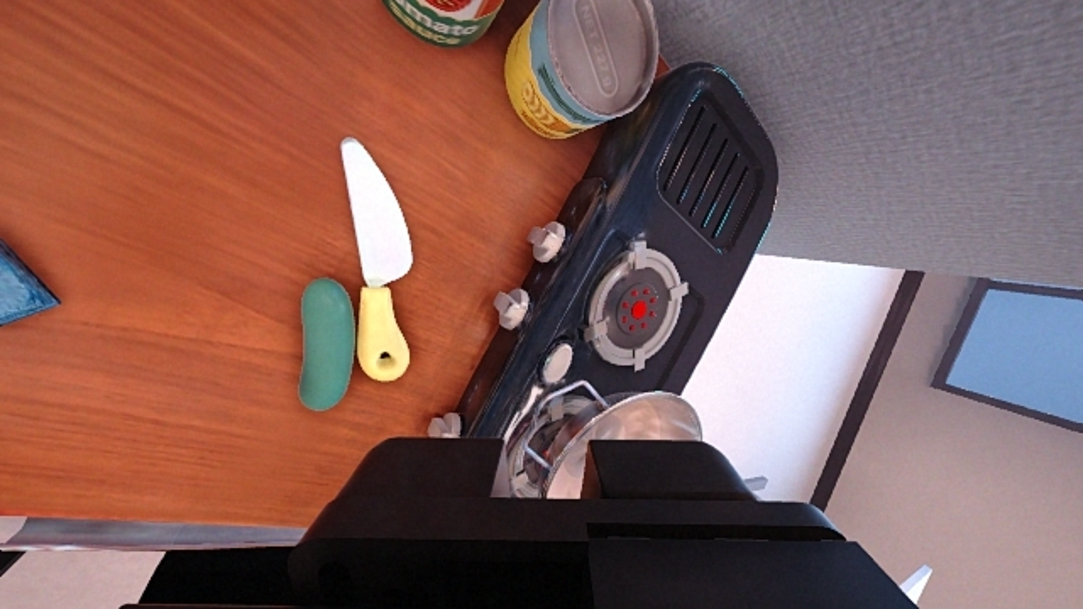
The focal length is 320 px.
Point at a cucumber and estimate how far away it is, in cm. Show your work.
Pixel: (318, 305)
Opposite edges: (324, 409), (329, 279)
Size in pixels = sqrt((329 - 324)**2 + (409 - 279)**2) = 130 px
Real size ~ 7.0 cm
Distance = focal length * real size / size in pixels = 320 * 7.0 / 130 = 17.2 cm
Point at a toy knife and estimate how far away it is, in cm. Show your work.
Pixel: (374, 212)
Opposite edges: (372, 160), (390, 380)
Size in pixels = sqrt((390 - 372)**2 + (380 - 160)**2) = 221 px
Real size ~ 12.2 cm
Distance = focal length * real size / size in pixels = 320 * 12.2 / 221 = 17.7 cm
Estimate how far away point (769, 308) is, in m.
1.70
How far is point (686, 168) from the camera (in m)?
0.22
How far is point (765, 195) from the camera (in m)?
0.26
